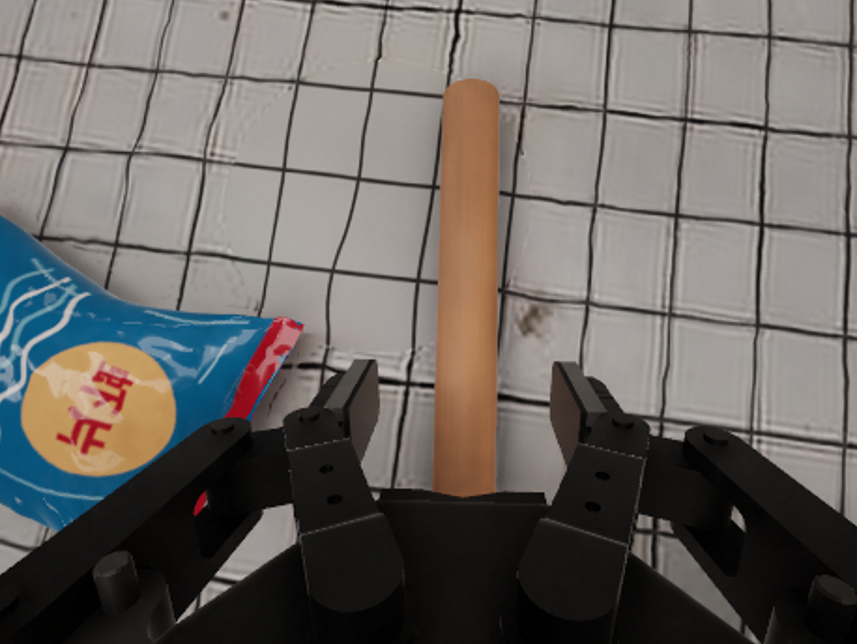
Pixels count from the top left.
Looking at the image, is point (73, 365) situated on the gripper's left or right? left
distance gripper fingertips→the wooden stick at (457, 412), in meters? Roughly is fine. Distance is 0.03 m.
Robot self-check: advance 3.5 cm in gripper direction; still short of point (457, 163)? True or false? True
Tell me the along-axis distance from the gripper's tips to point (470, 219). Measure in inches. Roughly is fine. Around 2 in to go.
